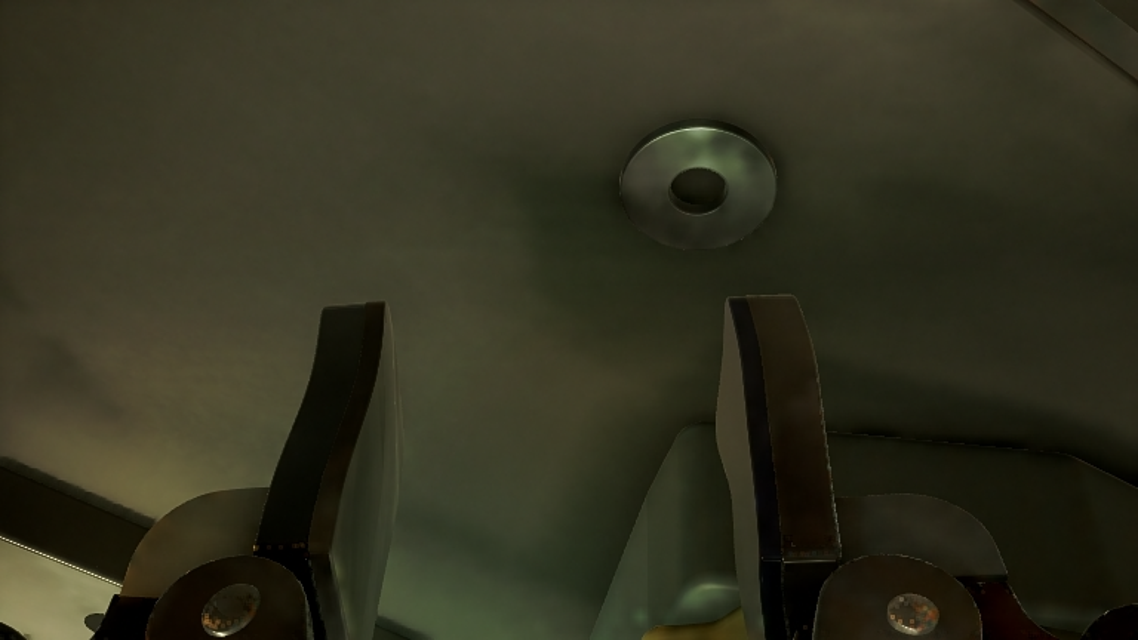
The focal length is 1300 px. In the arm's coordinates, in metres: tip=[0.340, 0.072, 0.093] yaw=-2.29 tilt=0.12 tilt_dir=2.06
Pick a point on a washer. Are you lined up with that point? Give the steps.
Washer: at (728, 222)
Where the gripper would land: (573, 200)
Offset right in the picture ≈ 0.020 m
Offset up in the picture ≈ -0.001 m
Picture right, in the arm's axes = (cos(yaw), sin(yaw)) = (cos(-2.29), sin(-2.29)) = (-0.659, -0.752)
Picture up, in the arm's axes = (-sin(yaw), cos(yaw)) = (0.752, -0.659)
Move = offset right * picture right + offset up * picture up = 0.020 * (-0.659, -0.752) + (-0.001) * (0.752, -0.659) = (-0.014, -0.014) m
Target = tip + move = (0.340, 0.072) + (-0.014, -0.014) = (0.326, 0.058) m
Distance to move = sqrt((-0.014)^2 + (-0.014)^2) = 0.01980 m
Lined up (within 0.02 m)? 0.01980 < 0.02, so yes
